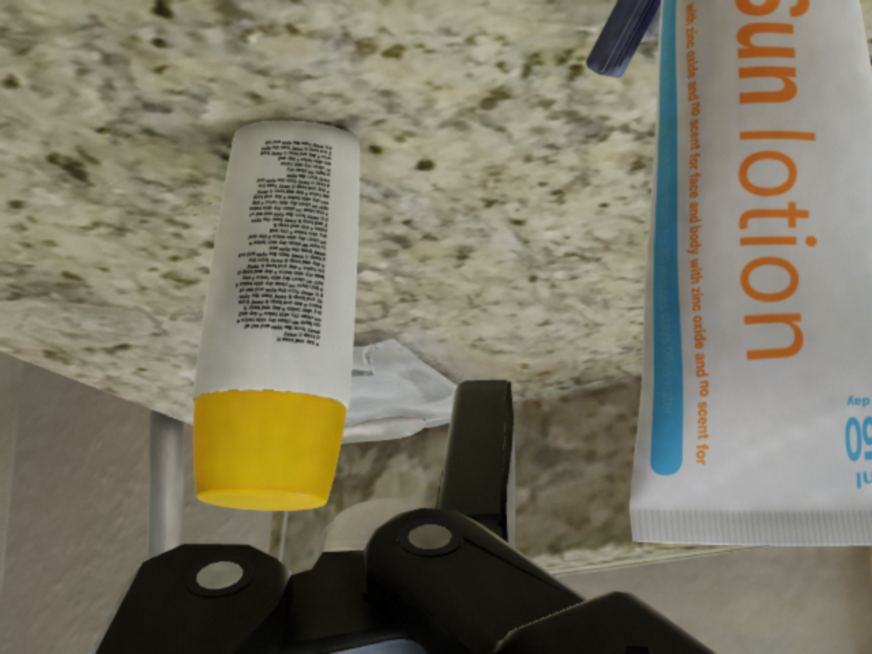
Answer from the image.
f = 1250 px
> Is the gripper lined up with the white tube near (769, 230) to within 24 mm? Return a boolean.
true
> If I wanted my jaws lined up with the small white bottle near (299, 337), how far would I slide sideways, in millimeters?
It comes to 102 mm left.
> What side-to-side motion aligns the claw with point (134, 267), in millimeters?
186 mm left or so.
> How far should the hand move laterally to line up with point (579, 523), in millimeters?
That's 18 mm left.
